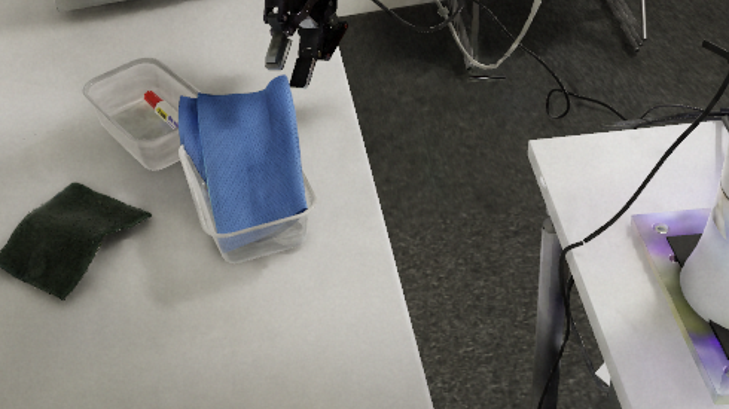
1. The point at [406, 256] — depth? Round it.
85 inches
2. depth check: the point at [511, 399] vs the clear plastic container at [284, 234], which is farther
the point at [511, 399]
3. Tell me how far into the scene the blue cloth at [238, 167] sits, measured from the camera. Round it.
37 inches
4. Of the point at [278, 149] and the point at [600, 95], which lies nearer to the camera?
the point at [278, 149]
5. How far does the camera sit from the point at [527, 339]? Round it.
77 inches
